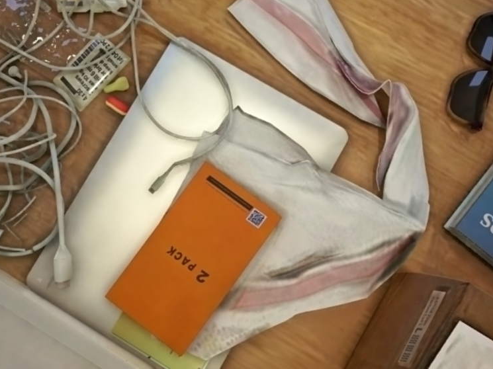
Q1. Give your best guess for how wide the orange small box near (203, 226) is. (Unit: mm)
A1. 95

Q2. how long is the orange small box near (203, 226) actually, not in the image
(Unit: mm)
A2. 170

